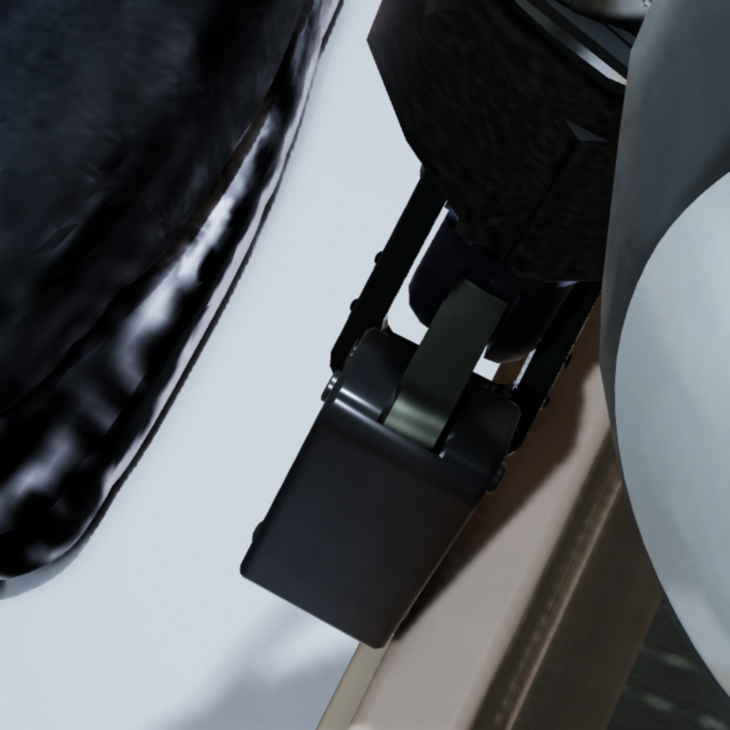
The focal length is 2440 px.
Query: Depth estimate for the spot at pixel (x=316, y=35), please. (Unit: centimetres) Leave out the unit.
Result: 71.1
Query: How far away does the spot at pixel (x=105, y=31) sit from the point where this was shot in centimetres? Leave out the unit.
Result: 63.7
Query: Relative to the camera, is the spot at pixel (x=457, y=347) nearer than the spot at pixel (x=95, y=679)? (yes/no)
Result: Yes.
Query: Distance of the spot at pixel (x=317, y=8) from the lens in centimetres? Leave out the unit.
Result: 70.8
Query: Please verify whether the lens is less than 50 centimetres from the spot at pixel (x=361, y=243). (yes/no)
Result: No.
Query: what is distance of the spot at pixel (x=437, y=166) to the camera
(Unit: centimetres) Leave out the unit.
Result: 36.3
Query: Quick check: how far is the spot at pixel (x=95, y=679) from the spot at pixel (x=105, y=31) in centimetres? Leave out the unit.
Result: 16.8
